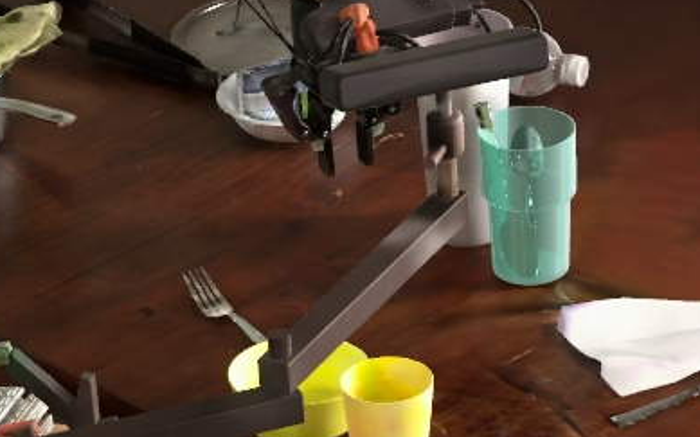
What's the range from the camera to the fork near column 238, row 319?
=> 4.42 m.
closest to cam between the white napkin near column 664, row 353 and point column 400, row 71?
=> Point column 400, row 71.
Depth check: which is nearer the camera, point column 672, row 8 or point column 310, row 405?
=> Point column 310, row 405.
